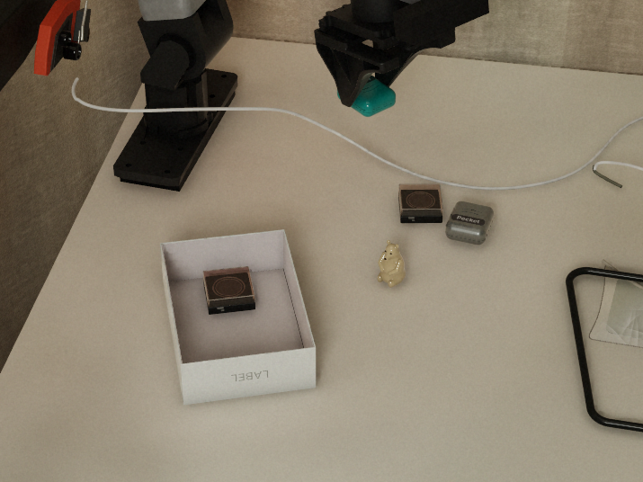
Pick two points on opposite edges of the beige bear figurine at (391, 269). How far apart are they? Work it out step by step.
Actual size ≈ 4.3 cm
Opposite edges: (390, 287), (393, 243)
Apparent size = √((393 - 390)² + (287 - 243)²) = 44 px
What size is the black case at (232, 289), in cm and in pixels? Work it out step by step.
Actual size ≈ 4.4 cm
Opposite edges: (205, 292), (253, 287)
Apparent size = √((253 - 205)² + (292 - 287)²) = 48 px
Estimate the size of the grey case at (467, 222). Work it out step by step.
Actual size ≈ 4.2 cm
Opposite edges: (448, 218), (491, 227)
Apparent size = √((491 - 448)² + (227 - 218)²) = 44 px
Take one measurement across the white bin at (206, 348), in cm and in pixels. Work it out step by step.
Actual size ≈ 12.0 cm
Opposite edges: (170, 324), (304, 306)
Apparent size = √((304 - 170)² + (324 - 306)²) = 135 px
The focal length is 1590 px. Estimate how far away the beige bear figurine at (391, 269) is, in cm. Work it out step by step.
Depth = focal length × actual size / apparent size = 1590 × 4.3 / 44 = 155.4 cm
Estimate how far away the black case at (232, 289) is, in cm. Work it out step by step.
Depth = focal length × actual size / apparent size = 1590 × 4.4 / 48 = 145.8 cm
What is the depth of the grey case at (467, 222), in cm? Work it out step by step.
Depth = focal length × actual size / apparent size = 1590 × 4.2 / 44 = 151.8 cm
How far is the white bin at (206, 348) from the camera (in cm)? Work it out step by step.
Depth = focal length × actual size / apparent size = 1590 × 12.0 / 135 = 141.3 cm
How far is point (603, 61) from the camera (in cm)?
180.6
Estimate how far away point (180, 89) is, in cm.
158.1
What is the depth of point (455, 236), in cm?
153.5
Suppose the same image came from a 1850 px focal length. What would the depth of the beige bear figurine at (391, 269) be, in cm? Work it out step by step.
Depth = focal length × actual size / apparent size = 1850 × 4.3 / 44 = 180.8 cm
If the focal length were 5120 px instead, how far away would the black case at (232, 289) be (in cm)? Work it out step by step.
Depth = focal length × actual size / apparent size = 5120 × 4.4 / 48 = 469.3 cm
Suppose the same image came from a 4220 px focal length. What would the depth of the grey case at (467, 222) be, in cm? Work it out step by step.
Depth = focal length × actual size / apparent size = 4220 × 4.2 / 44 = 402.8 cm
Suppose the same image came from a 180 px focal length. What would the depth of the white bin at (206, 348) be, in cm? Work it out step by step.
Depth = focal length × actual size / apparent size = 180 × 12.0 / 135 = 16.0 cm
